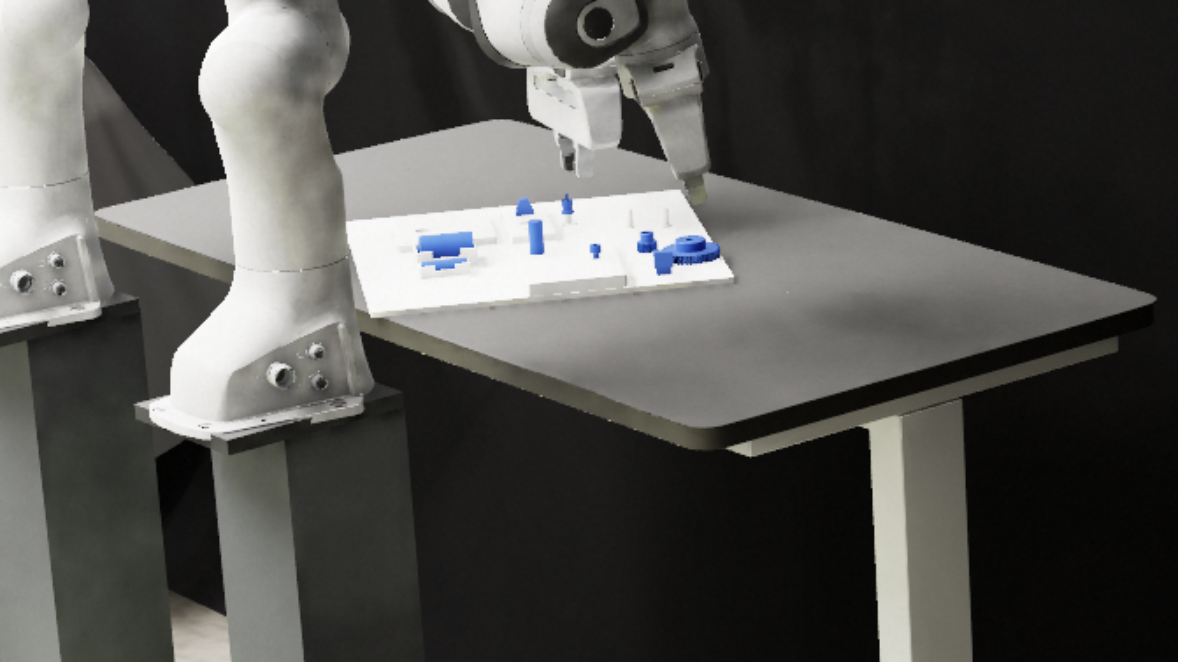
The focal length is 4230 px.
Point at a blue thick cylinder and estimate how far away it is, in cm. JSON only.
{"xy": [446, 248], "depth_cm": 455.0}
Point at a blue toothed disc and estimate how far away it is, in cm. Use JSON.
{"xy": [697, 244], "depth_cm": 450.8}
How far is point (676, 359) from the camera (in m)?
4.194
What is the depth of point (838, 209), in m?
4.700
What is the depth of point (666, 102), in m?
4.131
